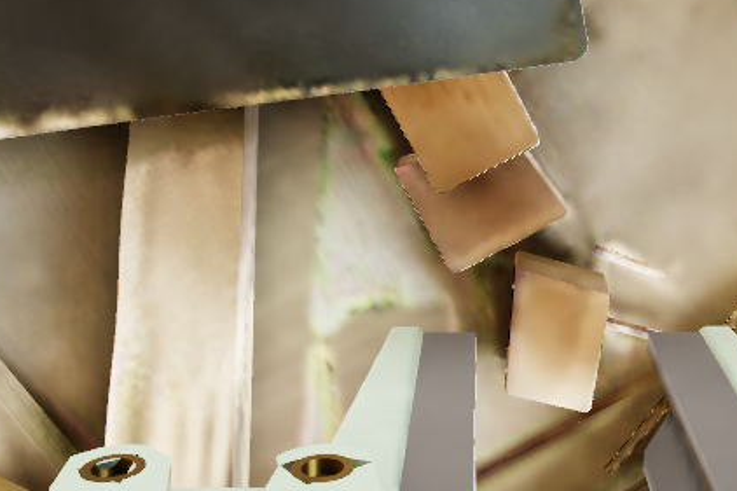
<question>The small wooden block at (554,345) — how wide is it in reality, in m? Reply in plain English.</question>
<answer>The width across the small wooden block at (554,345) works out to 0.014 m.</answer>
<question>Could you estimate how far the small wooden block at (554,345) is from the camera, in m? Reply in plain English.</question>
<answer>In camera coordinates, the small wooden block at (554,345) has a depth of 0.167 m.</answer>
